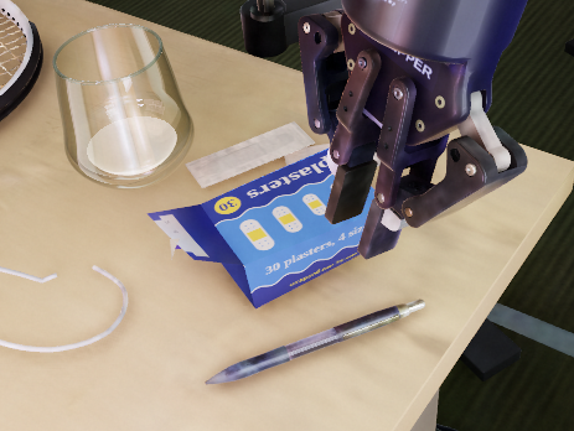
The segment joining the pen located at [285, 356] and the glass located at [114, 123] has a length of 196 millimetres.
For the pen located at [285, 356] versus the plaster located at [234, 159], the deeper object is the plaster.
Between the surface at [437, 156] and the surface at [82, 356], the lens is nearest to the surface at [437, 156].
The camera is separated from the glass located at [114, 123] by 535 millimetres.
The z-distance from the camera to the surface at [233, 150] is 620 millimetres.
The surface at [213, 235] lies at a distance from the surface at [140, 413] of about 112 millimetres.
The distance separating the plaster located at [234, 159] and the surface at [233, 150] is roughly 12 millimetres.
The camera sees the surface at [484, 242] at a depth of 531 millimetres.
